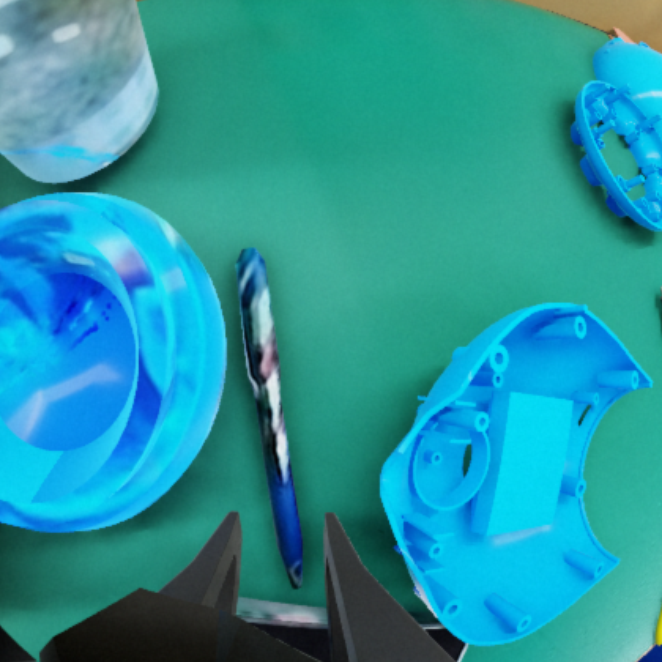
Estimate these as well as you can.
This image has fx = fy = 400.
Please verify whether the lens is less than 10 inches from the large blue plastic housing @ x=506, y=569. (yes/no)
yes
Estimate depth: the blue patterned pen @ x=275, y=432. (Unit: inches)
around 5.7 inches
How far is the surface at x=22, y=508 from where the picture was taken in inches?
around 2.8 inches
Estimate the distance between the camera and the surface at x=249, y=256. (Unit: inches)
around 6.0 inches
